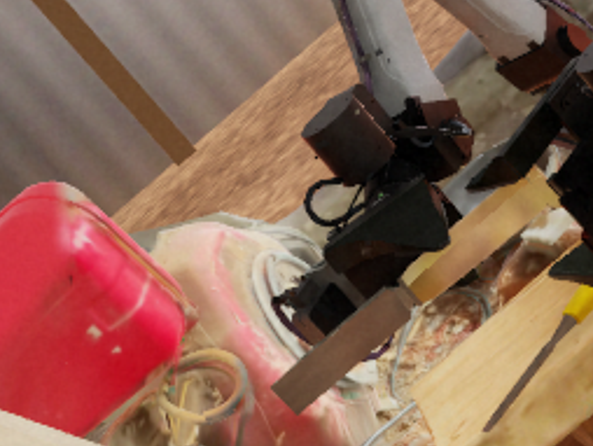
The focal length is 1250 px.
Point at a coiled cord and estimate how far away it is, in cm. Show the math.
Position in the image: (187, 360)
Endpoints: (189, 422), (214, 348)
Apparent span = sqrt((214 - 189)^2 + (422 - 348)^2) = 78 px
Physical span: about 8.7 cm
Depth = focal length * physical span / apparent span = 1250 * 8.7 / 78 = 139.4 cm
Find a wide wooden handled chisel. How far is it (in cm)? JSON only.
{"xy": [365, 321], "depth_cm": 90.6}
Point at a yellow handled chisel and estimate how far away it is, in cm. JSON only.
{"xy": [577, 307], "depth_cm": 110.9}
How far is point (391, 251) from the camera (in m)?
0.940
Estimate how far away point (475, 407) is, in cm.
111.9
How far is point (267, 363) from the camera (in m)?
1.462
